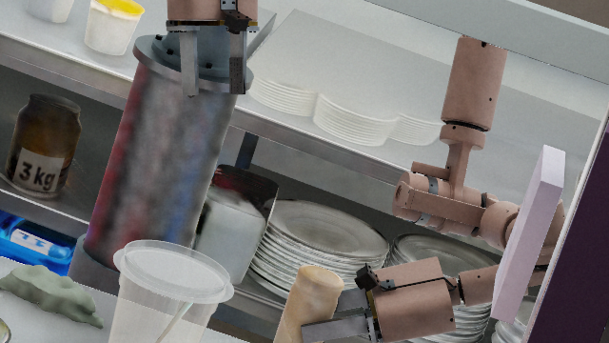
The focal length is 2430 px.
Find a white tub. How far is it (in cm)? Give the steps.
Position in the image: (116, 15)
Edges: (87, 21), (135, 30)
Apparent size = √((135 - 87)² + (30 - 21)²) = 49 px
Real size ≈ 8.8 cm
Distance from the camera = focal length × real size / apparent size = 2430 × 8.8 / 49 = 436.4 cm
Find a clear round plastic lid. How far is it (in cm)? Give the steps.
Position in the image: (178, 276)
Edges: (115, 253), (233, 289)
Apparent size = √((233 - 115)² + (289 - 253)²) = 123 px
Real size ≈ 15.7 cm
Distance from the camera = focal length × real size / apparent size = 2430 × 15.7 / 123 = 310.2 cm
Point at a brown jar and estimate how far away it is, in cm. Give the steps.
Position in the image: (37, 159)
Edges: (32, 189), (56, 95)
Apparent size = √((56 - 32)² + (189 - 95)²) = 97 px
Real size ≈ 18.6 cm
Distance from the camera = focal length × real size / apparent size = 2430 × 18.6 / 97 = 466.0 cm
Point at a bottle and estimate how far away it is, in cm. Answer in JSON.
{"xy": [318, 305], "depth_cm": 313.0}
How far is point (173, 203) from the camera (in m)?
3.62
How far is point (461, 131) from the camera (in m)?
3.40
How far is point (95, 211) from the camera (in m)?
3.67
